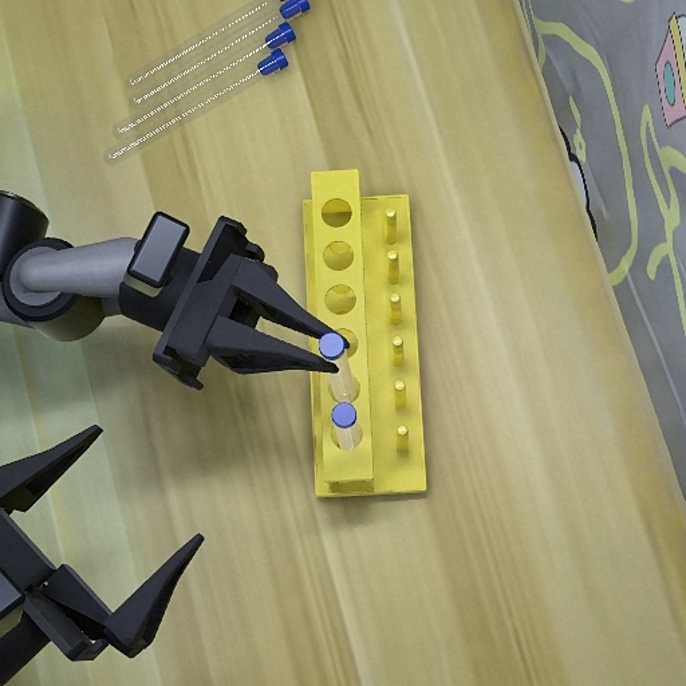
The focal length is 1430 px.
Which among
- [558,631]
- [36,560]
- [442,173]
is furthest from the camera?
[442,173]

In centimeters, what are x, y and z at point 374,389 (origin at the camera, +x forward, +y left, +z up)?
(107.1, -2.4, -3.5)

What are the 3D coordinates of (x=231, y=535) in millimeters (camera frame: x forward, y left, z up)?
(1066, 83, -143)

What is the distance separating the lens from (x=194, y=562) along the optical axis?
1.063 meters

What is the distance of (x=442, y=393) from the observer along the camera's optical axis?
108.2 centimetres

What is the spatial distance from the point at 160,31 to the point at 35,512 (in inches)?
15.53

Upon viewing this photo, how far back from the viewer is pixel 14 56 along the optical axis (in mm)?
1154

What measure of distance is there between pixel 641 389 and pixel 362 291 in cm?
23.1

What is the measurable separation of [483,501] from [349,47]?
0.376 m

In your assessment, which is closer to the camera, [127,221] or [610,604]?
[610,604]

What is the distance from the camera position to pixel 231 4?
115.6 cm

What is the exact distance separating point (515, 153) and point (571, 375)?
0.181m

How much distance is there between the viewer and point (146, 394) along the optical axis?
1.091 meters

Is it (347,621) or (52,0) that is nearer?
(347,621)

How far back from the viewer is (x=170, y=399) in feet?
3.574

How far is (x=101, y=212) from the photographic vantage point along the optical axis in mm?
1123

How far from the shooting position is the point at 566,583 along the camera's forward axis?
3.440 ft
